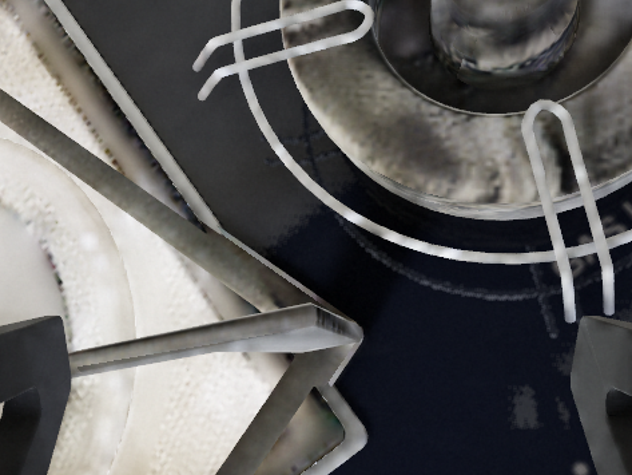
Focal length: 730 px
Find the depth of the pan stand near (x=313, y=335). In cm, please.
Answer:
17.9 centimeters.
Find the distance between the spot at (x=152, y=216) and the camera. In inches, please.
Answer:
9.5 inches.
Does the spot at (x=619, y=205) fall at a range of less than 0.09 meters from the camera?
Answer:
No.
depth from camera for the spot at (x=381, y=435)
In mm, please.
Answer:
214 millimeters.
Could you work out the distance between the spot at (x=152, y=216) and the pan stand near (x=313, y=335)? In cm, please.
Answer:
8.7 centimeters.
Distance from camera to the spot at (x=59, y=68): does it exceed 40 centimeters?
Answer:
No.
